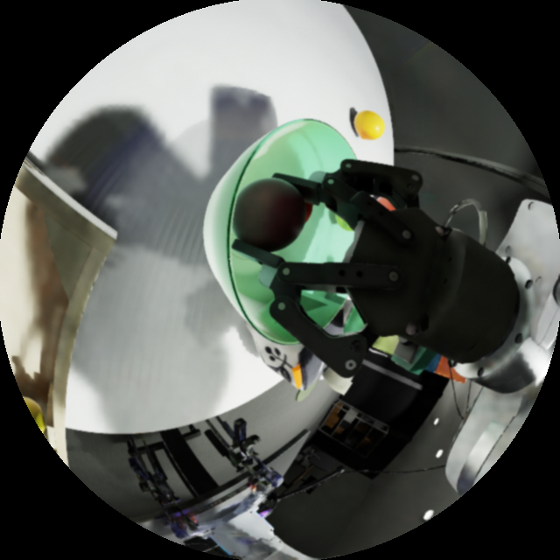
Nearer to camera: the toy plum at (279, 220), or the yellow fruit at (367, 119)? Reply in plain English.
The nearer one is the toy plum.
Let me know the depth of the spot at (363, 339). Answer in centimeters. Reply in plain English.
Close to 8.8 cm.
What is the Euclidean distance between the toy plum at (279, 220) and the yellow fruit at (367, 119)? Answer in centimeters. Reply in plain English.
I'd say 30.3 cm.
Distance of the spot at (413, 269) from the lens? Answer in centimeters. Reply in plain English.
I'd say 9.0 cm.
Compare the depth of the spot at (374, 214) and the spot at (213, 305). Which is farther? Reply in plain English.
Probably the spot at (213, 305).
